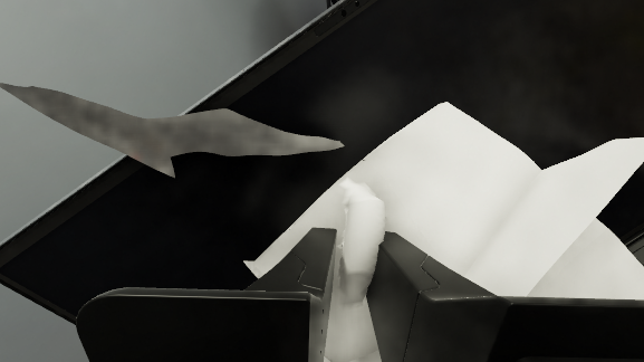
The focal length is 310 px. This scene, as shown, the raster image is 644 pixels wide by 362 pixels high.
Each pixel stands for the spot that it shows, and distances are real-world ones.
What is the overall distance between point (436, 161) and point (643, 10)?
0.447ft

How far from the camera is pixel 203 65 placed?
1369mm

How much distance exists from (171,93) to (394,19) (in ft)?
4.288

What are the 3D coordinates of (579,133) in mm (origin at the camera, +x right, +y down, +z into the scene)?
(132, -23, 160)

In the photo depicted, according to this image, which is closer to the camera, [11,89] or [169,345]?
[169,345]

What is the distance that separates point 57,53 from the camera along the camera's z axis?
3.078 feet

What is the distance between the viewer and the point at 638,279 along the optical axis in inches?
3.79

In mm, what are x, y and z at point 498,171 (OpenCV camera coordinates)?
(53, -2, 94)

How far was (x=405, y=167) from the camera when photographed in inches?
3.56

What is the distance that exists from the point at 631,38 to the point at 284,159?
16.7cm

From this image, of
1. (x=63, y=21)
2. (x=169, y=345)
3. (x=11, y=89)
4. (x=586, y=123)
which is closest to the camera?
(x=169, y=345)

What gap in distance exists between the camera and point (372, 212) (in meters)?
0.081

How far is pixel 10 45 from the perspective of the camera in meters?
0.853

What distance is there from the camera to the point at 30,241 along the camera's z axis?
10.9 cm

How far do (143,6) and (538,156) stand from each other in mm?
1408

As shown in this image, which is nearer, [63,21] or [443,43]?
[443,43]

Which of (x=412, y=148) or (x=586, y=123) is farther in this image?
(x=586, y=123)

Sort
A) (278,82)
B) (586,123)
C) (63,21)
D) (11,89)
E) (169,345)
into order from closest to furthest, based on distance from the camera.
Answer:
(169,345)
(11,89)
(278,82)
(586,123)
(63,21)

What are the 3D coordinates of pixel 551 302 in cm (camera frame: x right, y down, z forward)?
(2.8, 1.5, 3.6)

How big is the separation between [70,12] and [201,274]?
1235 millimetres

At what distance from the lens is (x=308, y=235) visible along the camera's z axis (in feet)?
0.286

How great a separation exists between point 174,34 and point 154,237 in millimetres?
1391

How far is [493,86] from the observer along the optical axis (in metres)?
0.136
